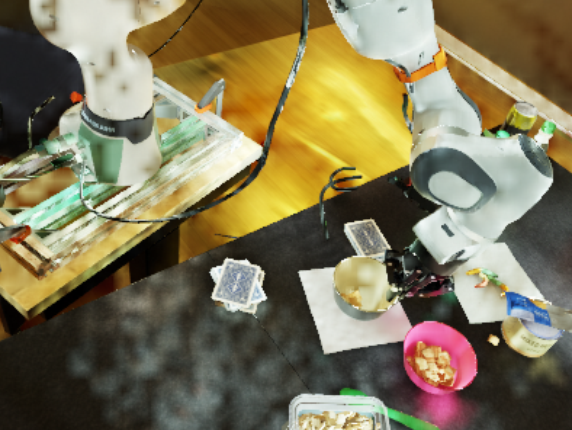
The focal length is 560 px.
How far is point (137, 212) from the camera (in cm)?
105.2
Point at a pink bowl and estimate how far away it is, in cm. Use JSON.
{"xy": [458, 349], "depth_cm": 92.9}
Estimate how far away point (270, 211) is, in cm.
213.3
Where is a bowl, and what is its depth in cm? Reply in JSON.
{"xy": [344, 275], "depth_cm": 98.5}
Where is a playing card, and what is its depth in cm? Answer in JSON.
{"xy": [233, 289], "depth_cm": 95.0}
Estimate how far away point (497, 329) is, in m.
1.00
